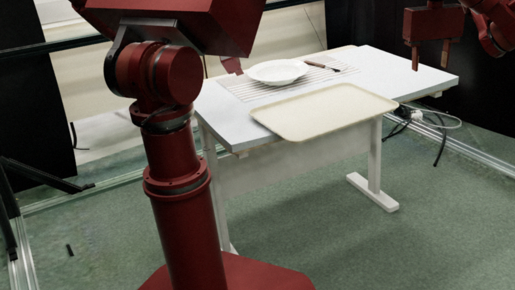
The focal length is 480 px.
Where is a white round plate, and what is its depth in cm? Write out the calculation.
Location: (291, 72)
Opposite edges: (247, 74), (308, 70)
Span in the image = sqrt((308 - 247)^2 + (74 - 70)^2) = 61 px
Physical span ≈ 20.7 cm
Depth = focal length * physical span / span in the image = 480 * 20.7 / 61 = 162.9 cm
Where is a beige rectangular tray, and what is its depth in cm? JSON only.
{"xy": [308, 121], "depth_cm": 133.6}
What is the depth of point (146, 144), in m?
0.946
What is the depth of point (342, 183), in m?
2.251
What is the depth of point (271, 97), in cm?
153.0
